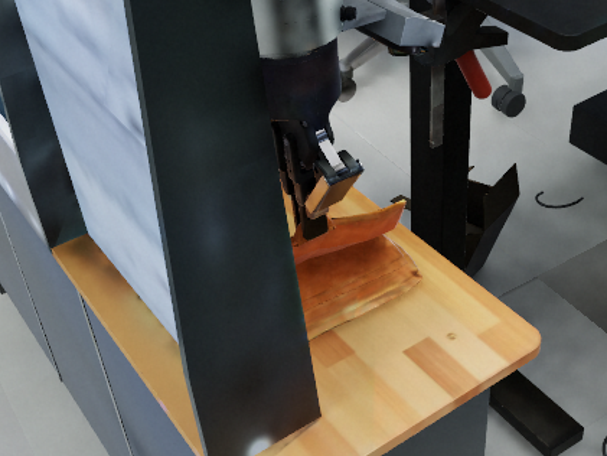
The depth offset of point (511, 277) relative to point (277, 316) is 1036 mm.
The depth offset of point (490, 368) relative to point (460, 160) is -553 mm.
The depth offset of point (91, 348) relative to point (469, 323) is 274 mm.
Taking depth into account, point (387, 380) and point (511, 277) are 971 mm apart.
